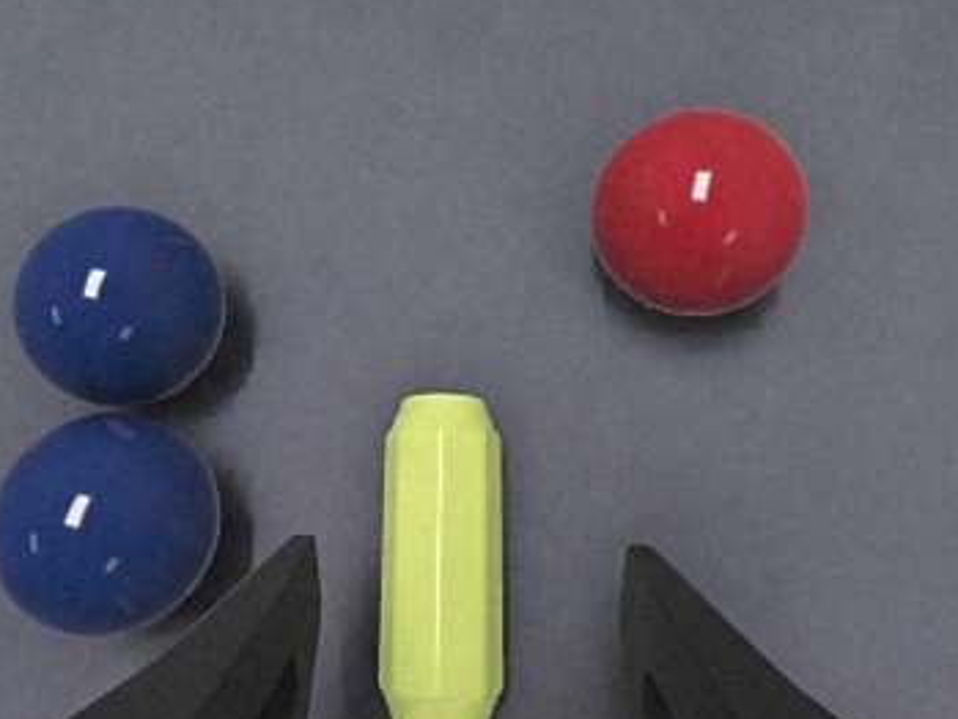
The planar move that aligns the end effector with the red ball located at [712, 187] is 3.4 cm right and 4.3 cm up.
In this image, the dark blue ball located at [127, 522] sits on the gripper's left.
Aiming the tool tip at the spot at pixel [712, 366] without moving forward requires 4.3 cm right and 0.6 cm up.
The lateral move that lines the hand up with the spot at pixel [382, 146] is 1.9 cm left.
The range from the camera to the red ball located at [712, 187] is 11.8 cm.
